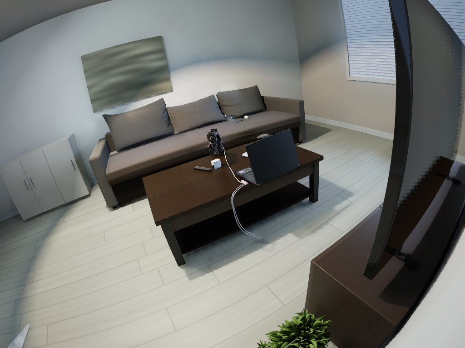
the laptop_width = 24.7 centimetres.
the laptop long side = 43.0 centimetres.
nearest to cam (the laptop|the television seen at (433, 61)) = The television.
